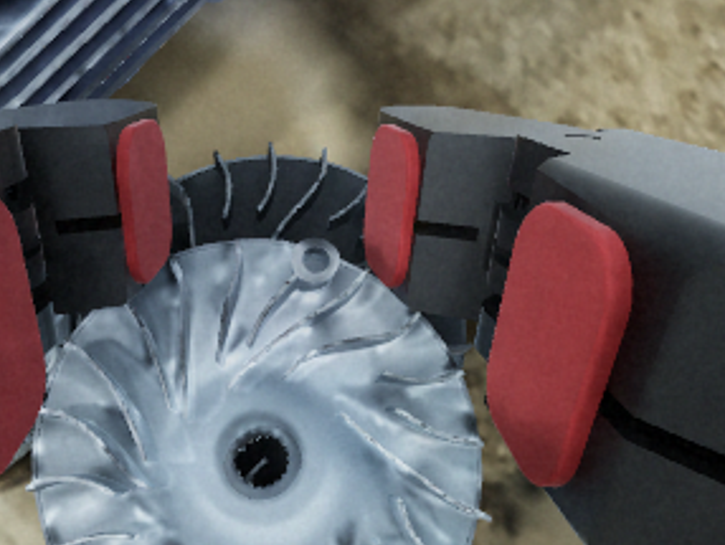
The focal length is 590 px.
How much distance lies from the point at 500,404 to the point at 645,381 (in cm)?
3.0

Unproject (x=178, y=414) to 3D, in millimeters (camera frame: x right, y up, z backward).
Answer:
(-53, -42, -158)

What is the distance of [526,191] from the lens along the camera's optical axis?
109mm

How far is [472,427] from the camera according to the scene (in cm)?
16.5

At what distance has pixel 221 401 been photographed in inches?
6.37

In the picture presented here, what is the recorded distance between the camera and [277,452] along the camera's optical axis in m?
0.172

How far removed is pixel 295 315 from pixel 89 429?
0.065 meters

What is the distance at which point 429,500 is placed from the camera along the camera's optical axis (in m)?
0.158

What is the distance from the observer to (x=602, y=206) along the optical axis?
74mm

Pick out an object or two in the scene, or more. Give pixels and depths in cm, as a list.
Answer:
- fan pulley [183, 520]: 14.8 cm

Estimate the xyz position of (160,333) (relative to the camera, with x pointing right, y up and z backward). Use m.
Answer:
(-0.059, -0.019, -0.163)

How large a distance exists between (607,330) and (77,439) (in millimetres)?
138

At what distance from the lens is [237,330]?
0.167 m

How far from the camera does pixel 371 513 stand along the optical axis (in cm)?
15.6
